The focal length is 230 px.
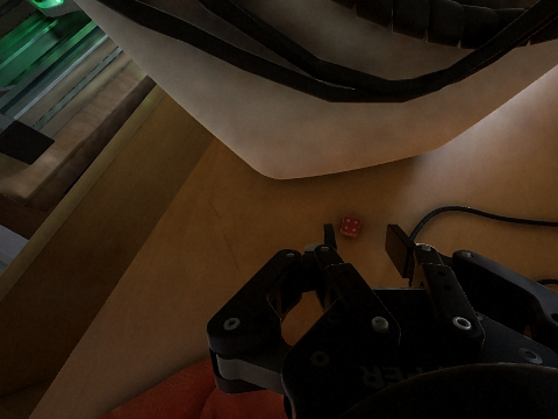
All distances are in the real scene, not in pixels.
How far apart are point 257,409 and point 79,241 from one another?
12.69 inches

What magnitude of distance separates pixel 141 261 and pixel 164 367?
90 mm

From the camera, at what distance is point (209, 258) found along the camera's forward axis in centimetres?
22.0

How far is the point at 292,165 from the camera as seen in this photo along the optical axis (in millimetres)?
173

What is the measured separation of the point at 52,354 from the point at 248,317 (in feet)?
1.473

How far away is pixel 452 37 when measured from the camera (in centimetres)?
6.0

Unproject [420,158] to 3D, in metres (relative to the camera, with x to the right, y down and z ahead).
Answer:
(0.152, -0.053, 0.214)

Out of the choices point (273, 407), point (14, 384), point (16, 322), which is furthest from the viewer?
point (14, 384)

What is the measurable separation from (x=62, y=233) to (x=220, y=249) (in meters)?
0.223

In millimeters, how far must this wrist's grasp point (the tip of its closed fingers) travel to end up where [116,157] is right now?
329

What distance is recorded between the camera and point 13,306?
1.018 feet

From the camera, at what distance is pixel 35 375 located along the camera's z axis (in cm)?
36.9

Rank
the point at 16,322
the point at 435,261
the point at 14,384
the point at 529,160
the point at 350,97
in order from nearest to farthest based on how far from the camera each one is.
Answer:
the point at 350,97 < the point at 435,261 < the point at 529,160 < the point at 16,322 < the point at 14,384

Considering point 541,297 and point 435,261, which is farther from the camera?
point 435,261

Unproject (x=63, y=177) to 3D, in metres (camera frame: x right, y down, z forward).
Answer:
(-0.256, -0.040, 0.335)

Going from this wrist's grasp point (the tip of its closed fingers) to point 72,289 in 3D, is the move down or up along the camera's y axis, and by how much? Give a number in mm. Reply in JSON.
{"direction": "down", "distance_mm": 88}

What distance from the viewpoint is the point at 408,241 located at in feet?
0.414

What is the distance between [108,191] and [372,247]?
34.7cm

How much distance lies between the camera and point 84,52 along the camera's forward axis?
0.327 metres

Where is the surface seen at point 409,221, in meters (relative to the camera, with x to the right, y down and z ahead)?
(0.128, 0.011, 0.197)

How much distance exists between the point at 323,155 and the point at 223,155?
0.129 metres

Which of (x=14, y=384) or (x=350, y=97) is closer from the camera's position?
(x=350, y=97)

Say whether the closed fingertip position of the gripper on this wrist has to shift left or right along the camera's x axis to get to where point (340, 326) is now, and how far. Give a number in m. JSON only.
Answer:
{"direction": "left", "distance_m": 0.041}

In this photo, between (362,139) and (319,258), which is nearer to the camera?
(319,258)

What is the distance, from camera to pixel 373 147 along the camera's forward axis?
0.506 ft

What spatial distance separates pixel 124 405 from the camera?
0.185 metres

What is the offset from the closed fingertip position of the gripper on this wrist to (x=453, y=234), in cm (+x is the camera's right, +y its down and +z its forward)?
(10.4, 0.4, 2.3)
